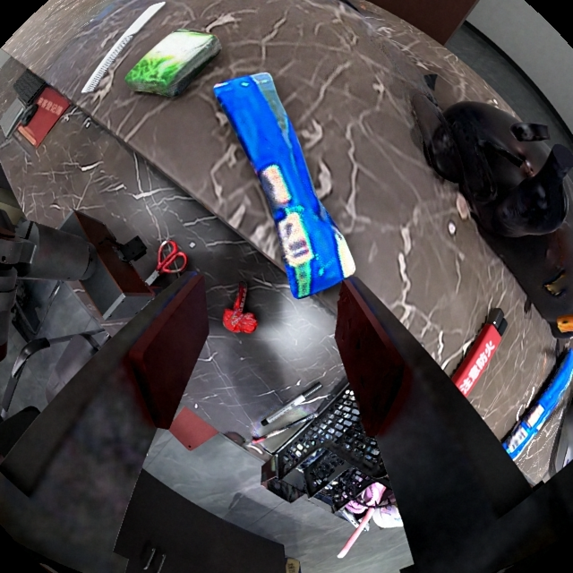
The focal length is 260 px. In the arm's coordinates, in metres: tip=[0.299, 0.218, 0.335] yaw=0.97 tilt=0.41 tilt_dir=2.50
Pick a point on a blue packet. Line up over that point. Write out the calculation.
Blue packet: at (310, 269)
Where the gripper would land: (271, 296)
Gap right in the image ≈ 0.022 m
Gap up in the image ≈ 0.019 m
Image right, in the arm's axes = (cos(yaw), sin(yaw)) = (cos(0.97), sin(0.97)) = (0.565, 0.825)
Image up, in the arm's axes = (-sin(yaw), cos(yaw)) = (-0.825, 0.565)
Move = gap right * image right + gap up * image up = 0.022 * (0.565, 0.825) + 0.019 * (-0.825, 0.565) = (-0.003, 0.029) m
New position = tip + move = (0.299, 0.218) + (-0.003, 0.029) = (0.296, 0.247) m
Length of the move = sqrt((-0.003)^2 + 0.029^2) = 0.029 m
Lined up before the move (within 0.02 m)? 0.029 >= 0.02, so no
